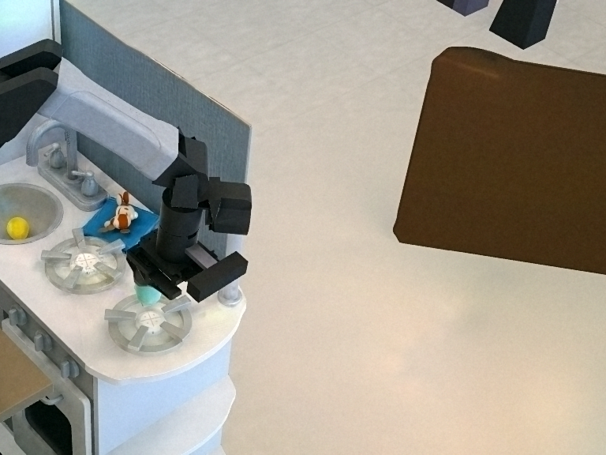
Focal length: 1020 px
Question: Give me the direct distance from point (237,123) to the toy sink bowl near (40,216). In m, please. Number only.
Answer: 0.50

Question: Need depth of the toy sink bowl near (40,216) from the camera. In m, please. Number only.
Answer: 1.85

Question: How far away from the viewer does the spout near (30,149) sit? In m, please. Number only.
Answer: 1.72

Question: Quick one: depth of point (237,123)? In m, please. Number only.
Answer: 1.55

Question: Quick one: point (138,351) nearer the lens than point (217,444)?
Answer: Yep

